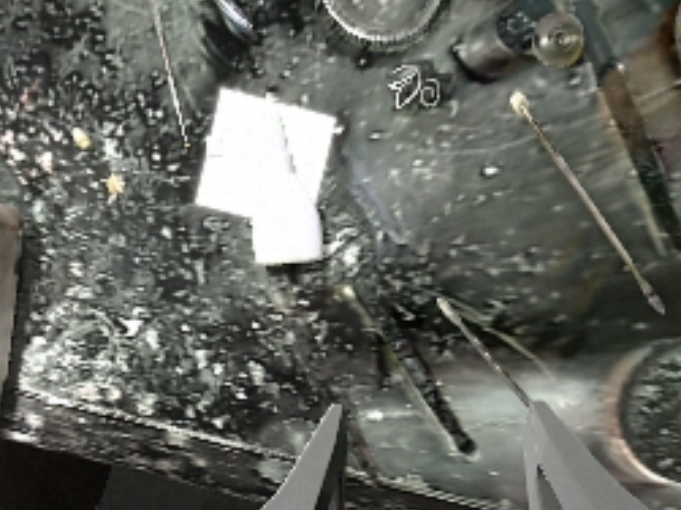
Let's figure out how wide the small round knob is. Reply in plain English. Somewhere near 3.1 cm.
